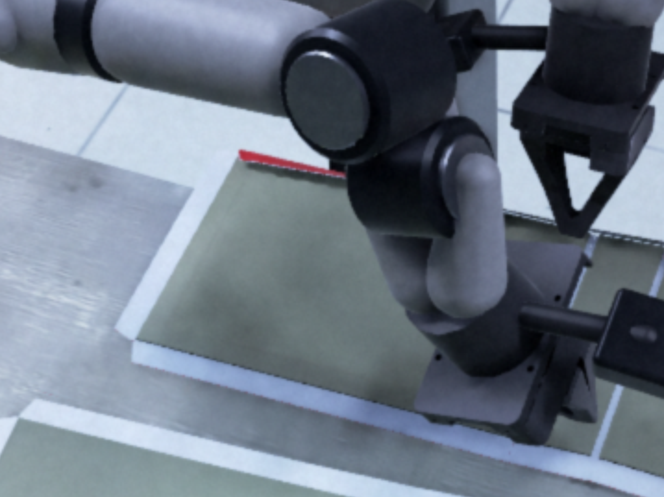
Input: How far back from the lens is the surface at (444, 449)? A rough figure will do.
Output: 108 centimetres.
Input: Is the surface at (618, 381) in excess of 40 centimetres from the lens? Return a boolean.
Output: True
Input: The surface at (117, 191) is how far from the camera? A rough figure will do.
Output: 123 centimetres.
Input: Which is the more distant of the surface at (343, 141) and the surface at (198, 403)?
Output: The surface at (198, 403).
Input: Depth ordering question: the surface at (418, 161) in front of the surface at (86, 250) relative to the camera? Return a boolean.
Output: True
